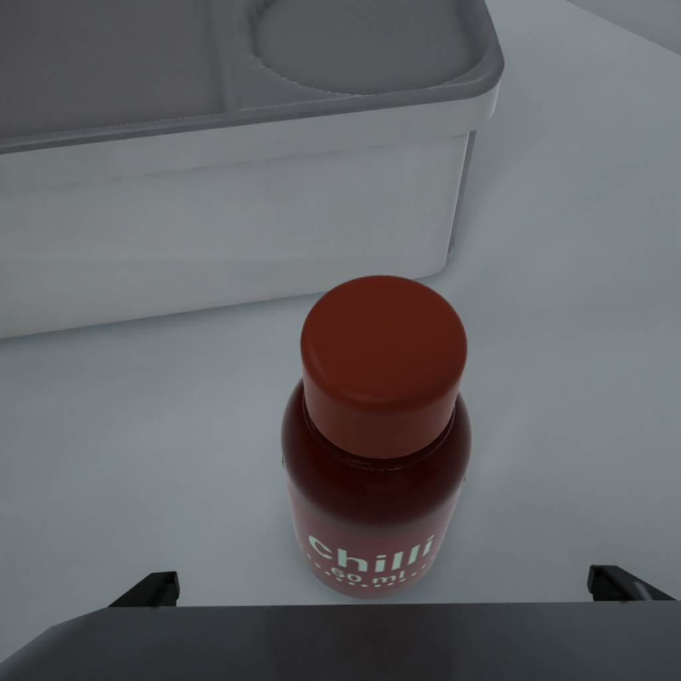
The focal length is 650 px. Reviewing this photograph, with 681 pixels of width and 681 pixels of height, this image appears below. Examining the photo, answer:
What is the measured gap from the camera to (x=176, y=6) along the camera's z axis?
225mm

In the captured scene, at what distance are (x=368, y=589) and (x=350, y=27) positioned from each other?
0.574 ft

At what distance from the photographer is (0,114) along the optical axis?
0.623ft

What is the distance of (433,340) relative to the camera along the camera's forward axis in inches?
4.54

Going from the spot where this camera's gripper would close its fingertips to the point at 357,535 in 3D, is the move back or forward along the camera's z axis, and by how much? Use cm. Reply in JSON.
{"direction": "forward", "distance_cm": 1.9}

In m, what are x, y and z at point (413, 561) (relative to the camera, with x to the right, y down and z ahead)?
(0.018, 0.055, 0.161)

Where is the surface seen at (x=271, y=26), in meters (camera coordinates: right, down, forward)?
(-0.023, -0.105, 0.217)

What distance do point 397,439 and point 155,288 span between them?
0.14 meters

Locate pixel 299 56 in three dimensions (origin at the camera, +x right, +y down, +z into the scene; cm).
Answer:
(-1.3, -9.0, 20.6)

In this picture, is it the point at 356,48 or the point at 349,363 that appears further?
the point at 356,48

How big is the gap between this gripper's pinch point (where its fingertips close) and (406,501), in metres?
0.02

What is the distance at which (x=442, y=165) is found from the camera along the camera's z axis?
20.8cm

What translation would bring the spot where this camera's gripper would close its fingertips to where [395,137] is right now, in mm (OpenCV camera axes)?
(8, -106, 72)

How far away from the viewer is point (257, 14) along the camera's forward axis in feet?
0.72

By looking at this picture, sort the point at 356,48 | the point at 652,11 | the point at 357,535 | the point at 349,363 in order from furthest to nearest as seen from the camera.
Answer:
the point at 652,11 → the point at 356,48 → the point at 357,535 → the point at 349,363

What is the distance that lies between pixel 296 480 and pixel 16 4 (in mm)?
201

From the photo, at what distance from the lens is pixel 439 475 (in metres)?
0.13

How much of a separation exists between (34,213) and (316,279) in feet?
0.32

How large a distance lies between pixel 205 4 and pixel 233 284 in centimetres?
9.7

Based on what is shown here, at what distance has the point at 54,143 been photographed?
0.574ft

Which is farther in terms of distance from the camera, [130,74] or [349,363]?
[130,74]

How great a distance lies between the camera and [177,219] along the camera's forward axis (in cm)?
20.6

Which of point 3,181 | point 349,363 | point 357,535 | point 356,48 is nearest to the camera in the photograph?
point 349,363

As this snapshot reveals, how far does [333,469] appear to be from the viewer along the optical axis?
12.9 cm

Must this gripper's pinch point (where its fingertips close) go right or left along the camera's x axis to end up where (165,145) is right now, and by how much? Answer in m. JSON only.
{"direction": "left", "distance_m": 0.058}
